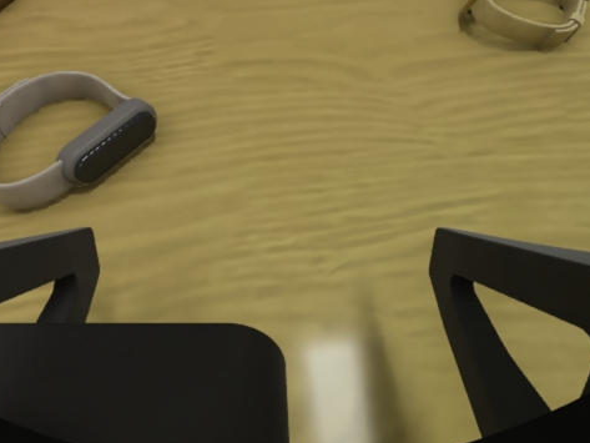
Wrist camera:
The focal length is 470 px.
Prompt: Depth to the cream band watch at 484,8, please.
Response: 9.8 inches.

Prompt: Distance between the grey band watch at 132,127 and the cream band watch at 484,8 please
Response: 7.3 inches.

Prompt: What's the camera depth reading for pixel 287,323?
Response: 6.8 inches.

Prompt: closest to cam between pixel 190,51 and the grey band watch at 132,127?
Response: The grey band watch at 132,127.

Prompt: How far does the camera sit from pixel 512,320?
Response: 7.0 inches.

Prompt: How far is pixel 512,320 from pixel 150,358?
Response: 6.5 inches.

